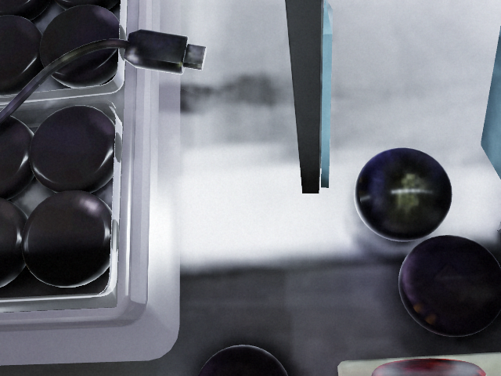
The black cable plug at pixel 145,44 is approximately 1.3 centimetres in width.
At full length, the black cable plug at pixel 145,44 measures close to 2.6 centimetres.
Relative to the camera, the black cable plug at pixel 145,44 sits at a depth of 17.8 centimetres.
